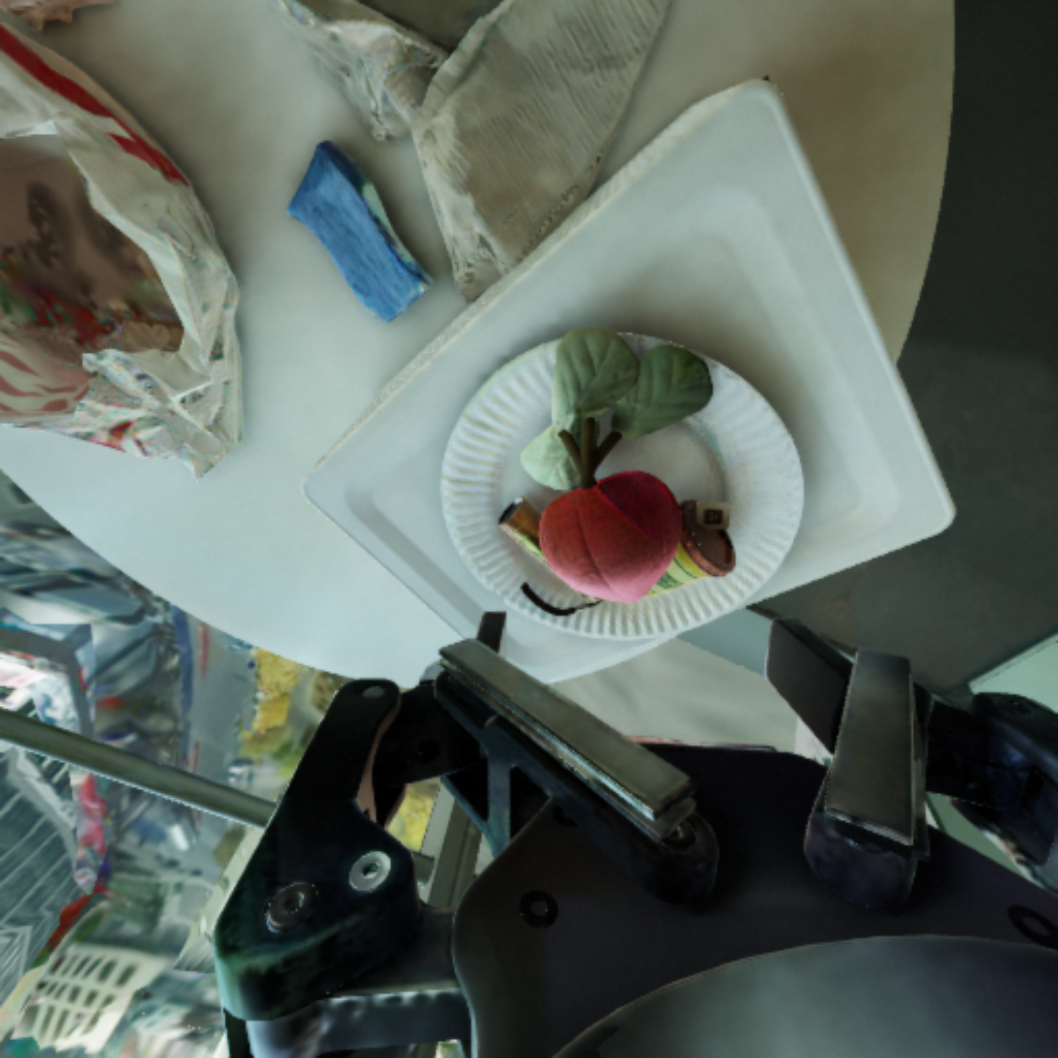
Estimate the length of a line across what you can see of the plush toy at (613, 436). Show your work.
True size ≈ 12.5 cm
Endpoints: (579, 590), (633, 351)
Size in the image = √((633 - 579)² + (590 - 351)²) = 245 px
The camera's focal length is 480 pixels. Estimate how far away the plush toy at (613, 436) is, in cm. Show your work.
Depth = focal length · true size / size in the image = 480 · 12.5 / 245 = 24.5 cm
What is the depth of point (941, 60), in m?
0.288
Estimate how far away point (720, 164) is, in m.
0.207
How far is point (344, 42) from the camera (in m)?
0.282
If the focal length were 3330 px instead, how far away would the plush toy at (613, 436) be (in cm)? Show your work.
Depth = focal length · true size / size in the image = 3330 · 12.5 / 245 = 169.9 cm
